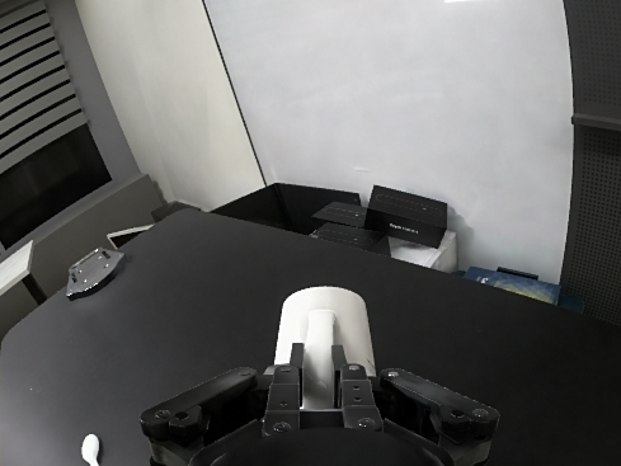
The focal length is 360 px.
What's the left-right and up-down distance between where the gripper is pointing and the white spoon at column 93, row 443? Tell me briefly.
Answer:
0.284 meters left and 0.184 meters down.
Suppose you drive the end effector forward by 0.3 meters. Would you still come up short of the white spoon at column 93, row 443?
Answer:
Nope.
